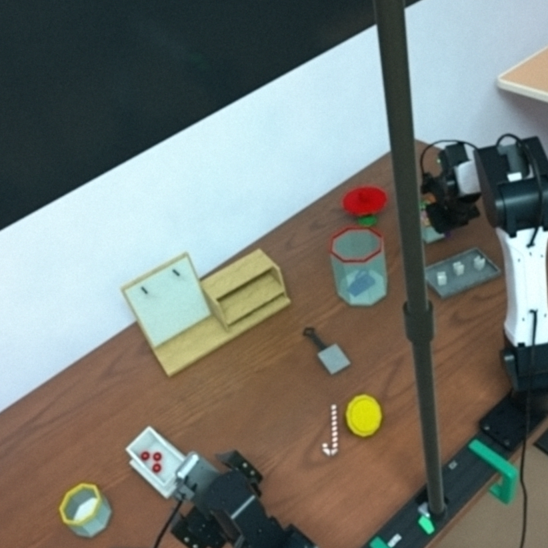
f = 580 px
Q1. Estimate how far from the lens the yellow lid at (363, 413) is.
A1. About 1.04 m.

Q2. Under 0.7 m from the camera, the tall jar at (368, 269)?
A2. No.

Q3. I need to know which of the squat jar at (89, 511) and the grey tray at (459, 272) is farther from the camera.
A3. The grey tray.

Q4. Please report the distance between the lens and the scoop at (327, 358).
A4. About 1.16 m.

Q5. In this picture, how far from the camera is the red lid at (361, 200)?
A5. About 1.43 m.

